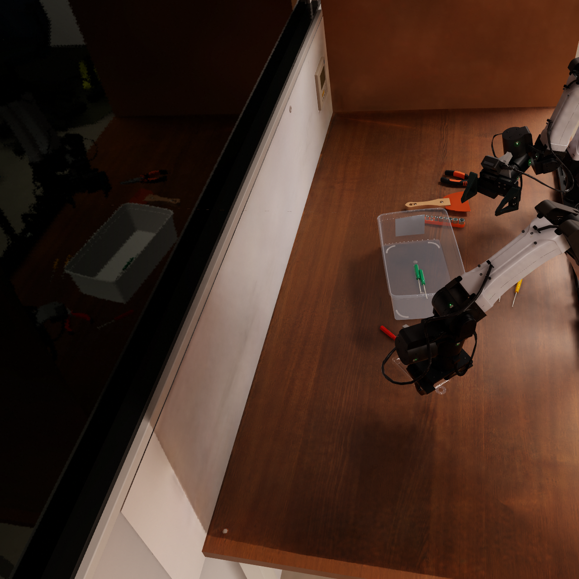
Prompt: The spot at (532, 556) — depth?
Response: Roughly 1.04 m.

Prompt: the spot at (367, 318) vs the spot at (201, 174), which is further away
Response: The spot at (367, 318).

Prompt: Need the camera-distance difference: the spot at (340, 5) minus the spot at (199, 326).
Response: Roughly 0.87 m.

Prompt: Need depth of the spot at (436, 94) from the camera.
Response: Roughly 2.10 m.

